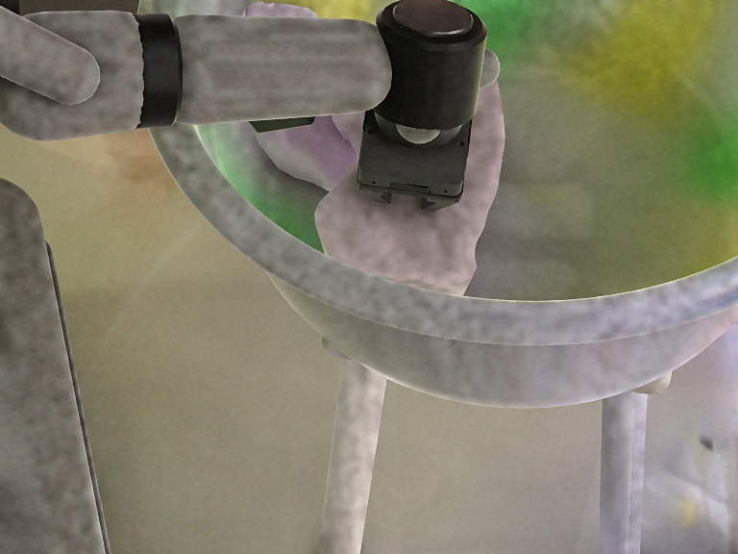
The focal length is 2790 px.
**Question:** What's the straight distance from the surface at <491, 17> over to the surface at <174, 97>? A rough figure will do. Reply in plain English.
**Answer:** Somewhere around 0.5 m.

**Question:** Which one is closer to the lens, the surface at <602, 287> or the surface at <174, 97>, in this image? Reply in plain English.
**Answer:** The surface at <174, 97> sits closer.

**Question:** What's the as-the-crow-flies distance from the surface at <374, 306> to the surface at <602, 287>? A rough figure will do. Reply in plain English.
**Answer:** About 0.3 m.

